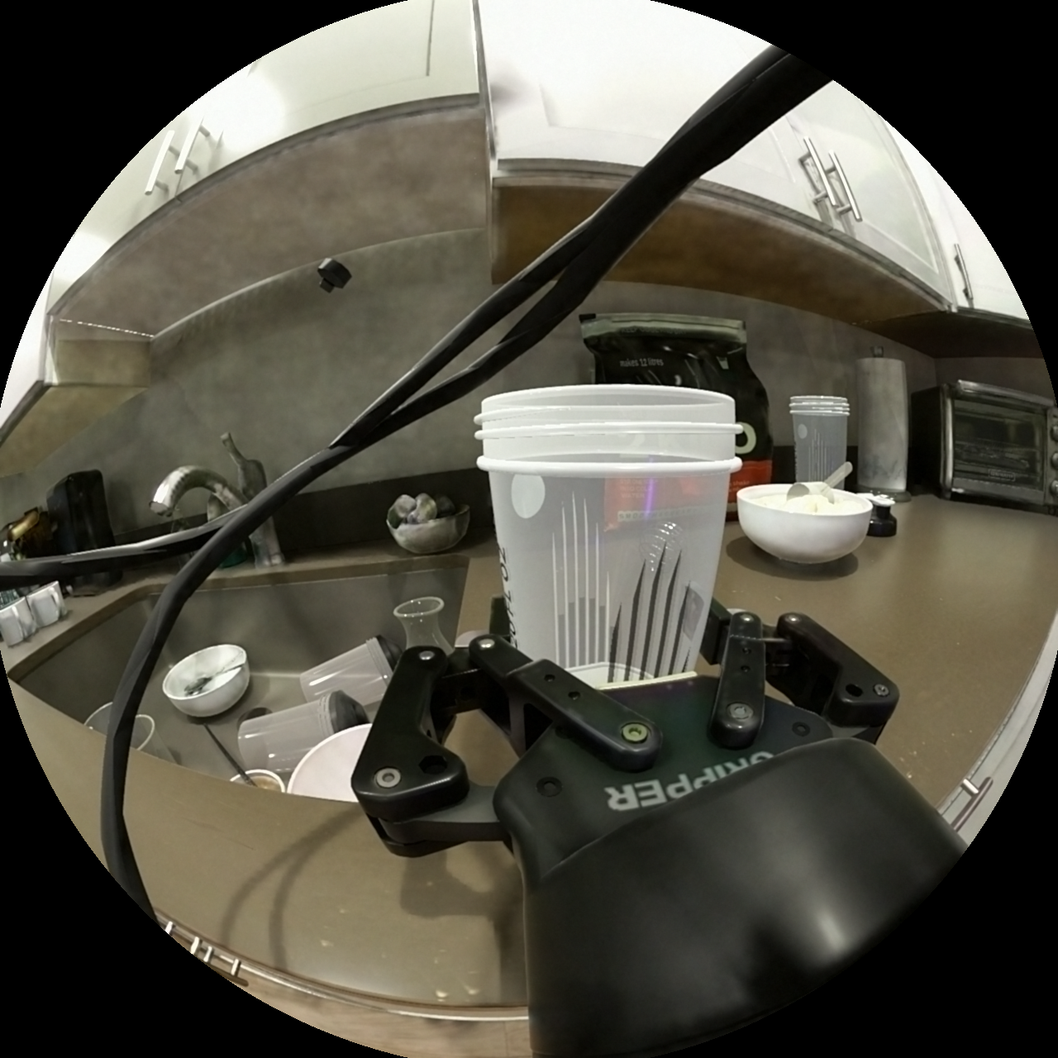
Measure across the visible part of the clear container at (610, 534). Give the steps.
True size ≈ 7.0 cm
Endpoints: (498, 544), (723, 525)
Size in pixels = √((723 − 498)² + (544 − 525)²) = 226 px
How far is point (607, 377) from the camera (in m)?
0.49
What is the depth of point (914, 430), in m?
0.63
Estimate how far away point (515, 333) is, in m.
0.07
